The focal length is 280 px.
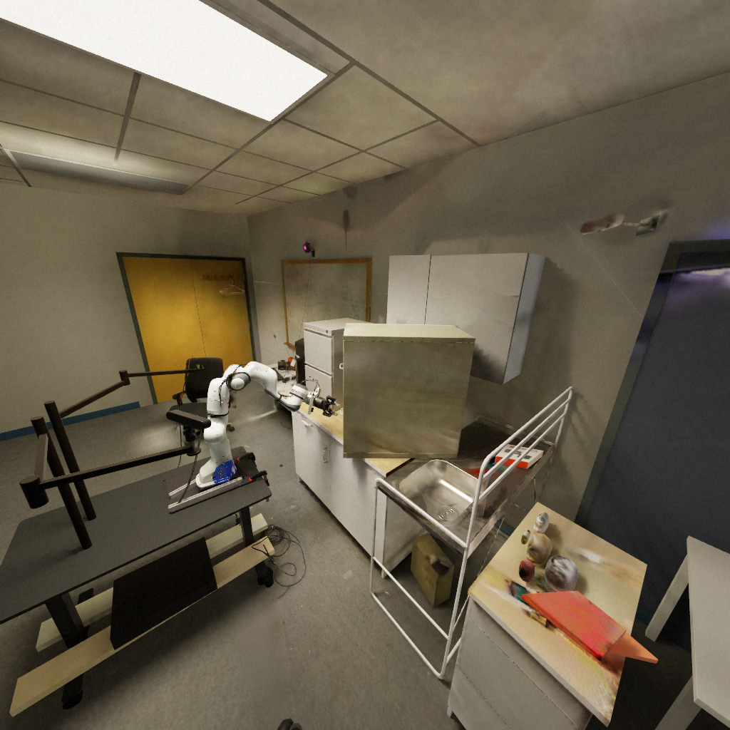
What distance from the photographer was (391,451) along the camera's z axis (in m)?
1.706

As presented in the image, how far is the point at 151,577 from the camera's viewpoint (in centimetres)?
167.2

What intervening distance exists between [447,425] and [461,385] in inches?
10.39

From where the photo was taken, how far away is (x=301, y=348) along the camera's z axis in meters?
2.812

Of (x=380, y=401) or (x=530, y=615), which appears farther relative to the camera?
(x=380, y=401)

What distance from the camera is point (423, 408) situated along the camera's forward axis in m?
1.618

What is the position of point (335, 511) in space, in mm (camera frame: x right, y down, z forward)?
(-237, 1174, 2220)

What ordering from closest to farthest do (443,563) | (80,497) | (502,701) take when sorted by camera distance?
(502,701)
(80,497)
(443,563)

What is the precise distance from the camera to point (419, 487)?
1.676 meters

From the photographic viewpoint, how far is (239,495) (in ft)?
5.331

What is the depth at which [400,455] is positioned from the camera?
171.7 centimetres

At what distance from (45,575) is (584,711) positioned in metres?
2.028

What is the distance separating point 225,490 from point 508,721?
1592 mm

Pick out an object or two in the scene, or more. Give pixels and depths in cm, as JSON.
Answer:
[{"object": "cabinet door", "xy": [409, 281], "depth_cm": 205.4}, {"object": "carton", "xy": [436, 565], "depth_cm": 170.7}]

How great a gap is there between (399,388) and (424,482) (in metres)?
0.632

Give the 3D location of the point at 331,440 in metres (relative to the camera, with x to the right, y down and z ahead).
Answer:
(-0.244, 0.555, 2.043)

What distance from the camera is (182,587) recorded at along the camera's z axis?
1624 mm

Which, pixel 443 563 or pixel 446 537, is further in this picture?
pixel 443 563
